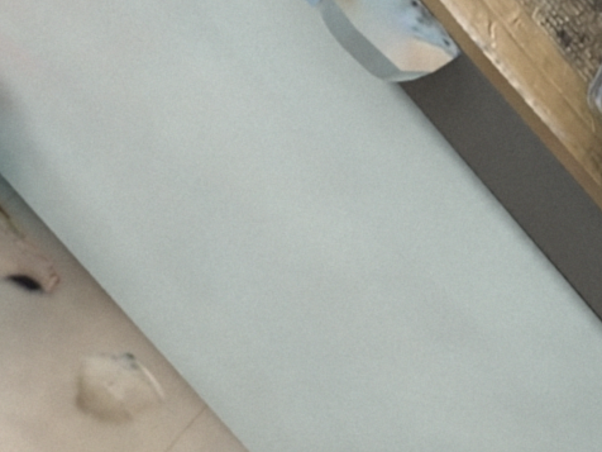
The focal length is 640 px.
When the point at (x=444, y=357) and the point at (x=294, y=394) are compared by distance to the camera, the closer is the point at (x=444, y=357).
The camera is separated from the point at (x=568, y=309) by 484 mm.
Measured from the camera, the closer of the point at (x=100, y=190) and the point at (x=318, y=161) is the point at (x=318, y=161).
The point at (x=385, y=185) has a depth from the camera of 504 mm.
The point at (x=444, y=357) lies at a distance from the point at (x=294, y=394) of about 272 mm.
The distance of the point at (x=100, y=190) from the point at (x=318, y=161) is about 364 mm.
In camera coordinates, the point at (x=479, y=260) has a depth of 498 mm.
